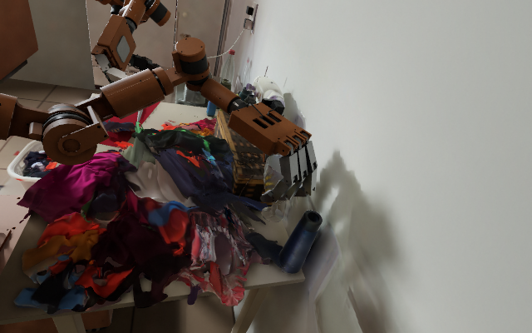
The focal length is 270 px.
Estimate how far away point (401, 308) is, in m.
0.446
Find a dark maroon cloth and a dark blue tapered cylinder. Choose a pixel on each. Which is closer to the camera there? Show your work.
Dark maroon cloth: at (104, 278), depth ≈ 58.1 cm
Dark blue tapered cylinder: at (292, 250), depth ≈ 67.5 cm
Comparison: 58.1 < 67.5
Answer: dark maroon cloth
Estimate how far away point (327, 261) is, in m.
0.650
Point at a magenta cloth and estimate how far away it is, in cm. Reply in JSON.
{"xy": [41, 196], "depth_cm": 67.8}
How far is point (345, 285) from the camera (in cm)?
58.4
